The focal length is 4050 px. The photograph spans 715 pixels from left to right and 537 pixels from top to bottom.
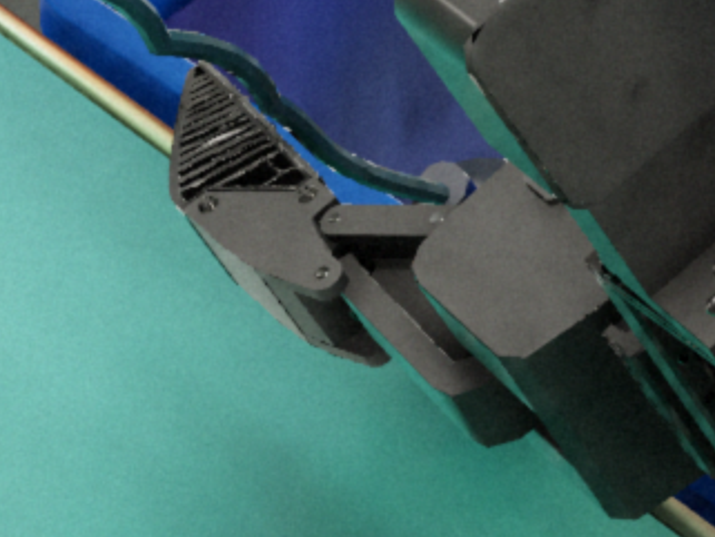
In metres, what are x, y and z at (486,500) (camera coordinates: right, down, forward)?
(0.031, 0.056, 0.983)

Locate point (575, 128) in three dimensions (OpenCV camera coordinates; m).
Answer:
(0.037, -0.024, 0.685)

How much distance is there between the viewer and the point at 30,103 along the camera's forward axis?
1.068 metres

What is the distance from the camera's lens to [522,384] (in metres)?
0.771

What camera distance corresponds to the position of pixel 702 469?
2.563 feet

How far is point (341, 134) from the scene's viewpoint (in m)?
1.749

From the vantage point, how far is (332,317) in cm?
83.8

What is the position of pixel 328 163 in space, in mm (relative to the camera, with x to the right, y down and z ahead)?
(-6, -23, 882)

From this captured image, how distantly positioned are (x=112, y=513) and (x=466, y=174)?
122 mm

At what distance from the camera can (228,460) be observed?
987 millimetres

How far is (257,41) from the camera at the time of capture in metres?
1.658

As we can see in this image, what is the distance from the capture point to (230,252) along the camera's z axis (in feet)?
2.765

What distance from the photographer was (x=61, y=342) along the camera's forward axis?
3.316 ft
